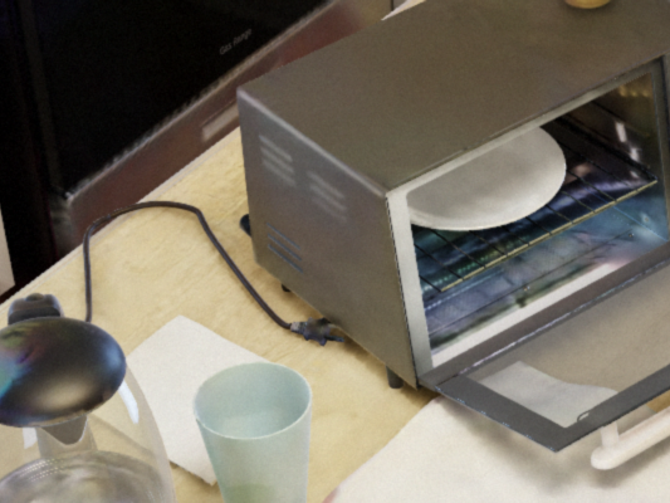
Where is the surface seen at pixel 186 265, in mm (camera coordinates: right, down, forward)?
(-131, 13, 2160)

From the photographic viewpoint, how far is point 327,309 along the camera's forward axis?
2037mm

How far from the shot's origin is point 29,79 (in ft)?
10.875

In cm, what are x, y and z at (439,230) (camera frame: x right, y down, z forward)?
(8.9, -1.8, 207.5)

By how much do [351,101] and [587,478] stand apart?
0.360 m

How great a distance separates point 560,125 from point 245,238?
0.298m

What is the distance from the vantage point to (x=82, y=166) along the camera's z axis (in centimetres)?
341.0

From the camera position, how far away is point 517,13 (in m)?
2.065

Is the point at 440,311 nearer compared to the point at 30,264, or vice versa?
the point at 440,311

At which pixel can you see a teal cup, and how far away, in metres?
[272, 397], 1.855 metres

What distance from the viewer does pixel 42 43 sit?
3.257 m

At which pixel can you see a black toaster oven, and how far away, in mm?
(611, 326), 1974 mm

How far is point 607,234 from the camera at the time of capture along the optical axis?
2099 mm

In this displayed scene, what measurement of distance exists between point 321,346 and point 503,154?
230 millimetres

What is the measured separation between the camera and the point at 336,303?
201.9cm

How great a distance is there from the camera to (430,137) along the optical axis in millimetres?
1928

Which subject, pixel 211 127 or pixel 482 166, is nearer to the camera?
pixel 482 166

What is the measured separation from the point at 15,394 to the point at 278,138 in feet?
1.265
